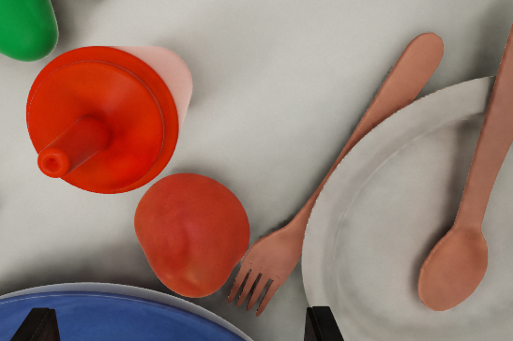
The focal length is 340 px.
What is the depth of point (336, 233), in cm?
17.0
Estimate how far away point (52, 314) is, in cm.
10.3
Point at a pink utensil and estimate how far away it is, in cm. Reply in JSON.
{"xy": [461, 269], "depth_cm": 19.2}
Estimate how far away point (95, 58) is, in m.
0.074
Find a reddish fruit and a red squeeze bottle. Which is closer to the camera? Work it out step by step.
Reddish fruit: pixel (192, 248), depth ≈ 13.4 cm
Red squeeze bottle: pixel (107, 91), depth ≈ 7.2 cm
Depths: 7.2 < 13.4
Closer: red squeeze bottle
